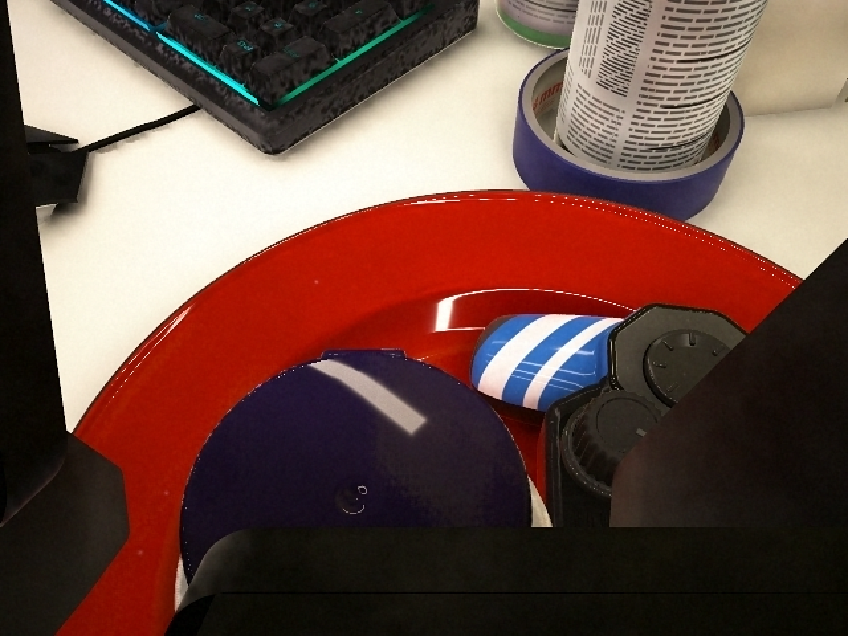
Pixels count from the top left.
To point the jaws dead-on at the point at <164, 24>, how much should they move horizontally and vertically in the gripper's own frame?
(A) left by 11 cm and up by 10 cm
(B) right by 11 cm and down by 10 cm
(C) left by 11 cm and down by 10 cm
(D) right by 11 cm and up by 10 cm
Answer:
A
Left or right of the gripper: the point at <457, 158>?
(A) left
(B) right
Answer:
B
My fingers vs the point at <773, 162>: how far apart, left to right?
(A) left by 15 cm
(B) right by 15 cm
Answer:
B
So how far away from us is the point at <164, 24> in this picture?
(A) 46 cm
(B) 32 cm
(C) 67 cm
Answer:
B
